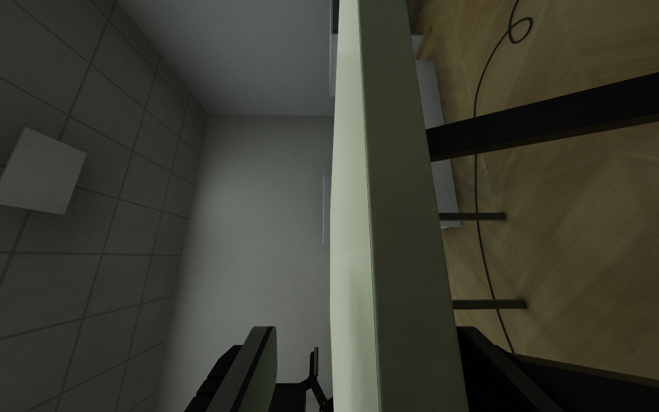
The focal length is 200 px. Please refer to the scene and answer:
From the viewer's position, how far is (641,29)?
0.48m

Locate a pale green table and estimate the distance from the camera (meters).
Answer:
(417, 347), 0.034 meters

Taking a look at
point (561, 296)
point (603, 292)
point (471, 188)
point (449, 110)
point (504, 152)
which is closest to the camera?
point (603, 292)

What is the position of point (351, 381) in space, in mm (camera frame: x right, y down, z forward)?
(8, 61, 68)

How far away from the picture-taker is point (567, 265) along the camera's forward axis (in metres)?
0.62

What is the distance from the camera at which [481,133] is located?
0.474ft

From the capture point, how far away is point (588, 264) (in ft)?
1.87

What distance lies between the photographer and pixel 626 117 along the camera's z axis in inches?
4.45

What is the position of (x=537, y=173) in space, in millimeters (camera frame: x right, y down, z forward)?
(758, -119, 713)

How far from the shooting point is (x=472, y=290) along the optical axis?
1.02 m

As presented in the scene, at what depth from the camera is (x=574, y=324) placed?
60.2 cm

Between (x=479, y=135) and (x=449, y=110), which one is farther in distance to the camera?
(x=449, y=110)

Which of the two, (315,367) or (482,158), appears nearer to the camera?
(315,367)

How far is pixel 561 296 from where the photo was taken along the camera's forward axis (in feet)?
2.09

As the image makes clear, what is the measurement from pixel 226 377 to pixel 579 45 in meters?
1.10

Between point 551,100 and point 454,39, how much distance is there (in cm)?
154.1

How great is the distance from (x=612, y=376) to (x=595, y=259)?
77.5 centimetres

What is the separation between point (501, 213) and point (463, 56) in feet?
3.01
